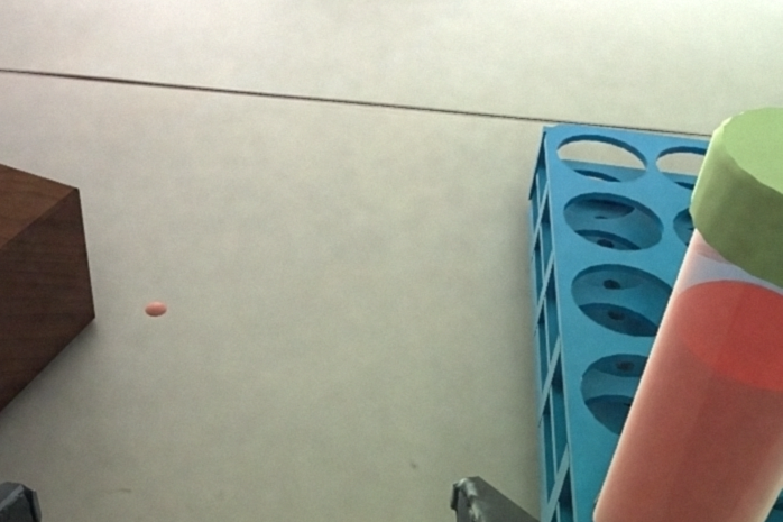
Is pixel 510,134 left or right of the robot hand?
Answer: Right.
Is pixel 697,217 left or right of the robot hand?
Answer: Right.
Sideways, where's pixel 322,269 compared to the fingertips?
Answer: 3 mm to the right.
In the camera's picture, would you move the gripper up or down to point at pixel 697,217?
Answer: Up.
Along the gripper's pointing direction, how far is the fingertip plane from pixel 322,269?
Answer: 168 mm.
